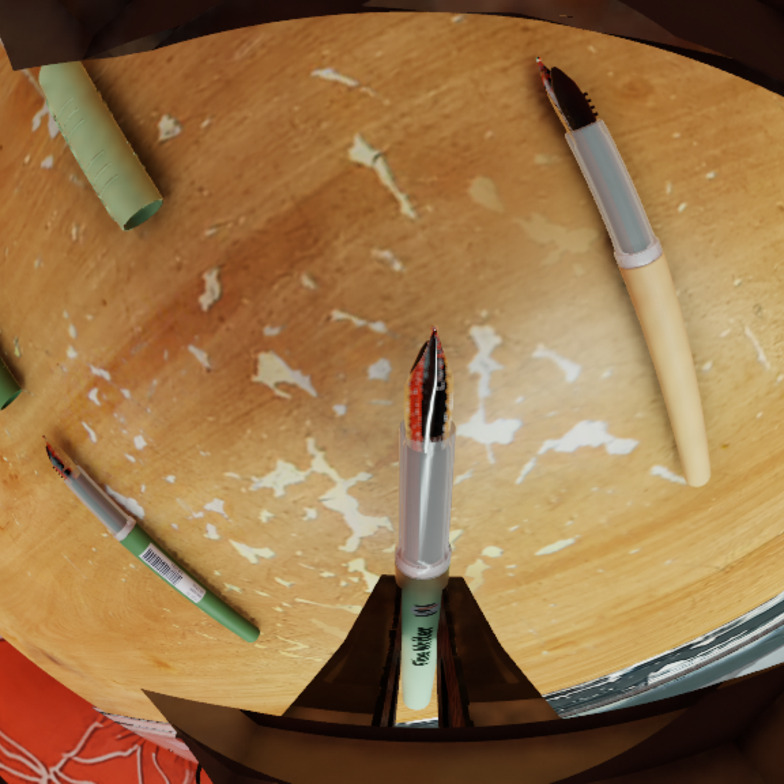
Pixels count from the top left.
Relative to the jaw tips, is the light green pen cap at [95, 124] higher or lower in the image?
The light green pen cap at [95, 124] is higher in the image.
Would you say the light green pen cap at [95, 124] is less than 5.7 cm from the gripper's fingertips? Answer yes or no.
no
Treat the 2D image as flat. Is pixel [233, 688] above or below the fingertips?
In the 2D image, pixel [233, 688] is below the fingertips.
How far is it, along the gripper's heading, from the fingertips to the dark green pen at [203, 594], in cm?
3.6 cm along the approach axis.
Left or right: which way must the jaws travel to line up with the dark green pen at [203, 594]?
The answer is left.
